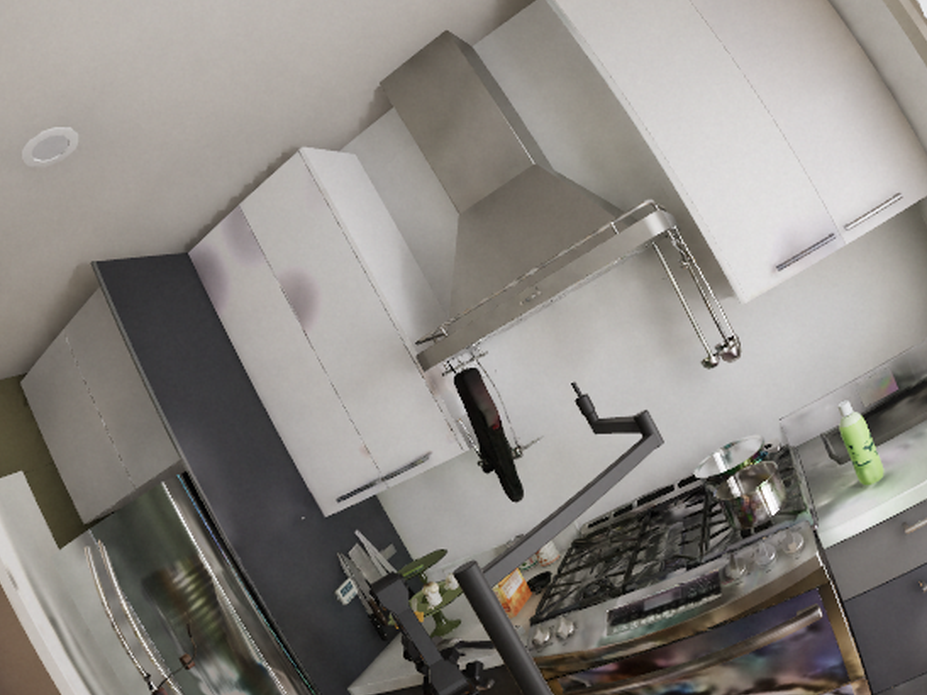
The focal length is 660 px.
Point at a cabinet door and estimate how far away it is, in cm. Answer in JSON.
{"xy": [255, 299], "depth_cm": 218.1}
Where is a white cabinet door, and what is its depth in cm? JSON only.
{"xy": [780, 29], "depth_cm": 131.5}
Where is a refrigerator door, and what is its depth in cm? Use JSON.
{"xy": [175, 533], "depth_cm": 178.7}
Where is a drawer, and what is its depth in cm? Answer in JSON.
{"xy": [904, 534], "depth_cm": 112.5}
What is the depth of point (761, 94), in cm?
137.5
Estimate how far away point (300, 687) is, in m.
1.780
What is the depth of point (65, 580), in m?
2.186
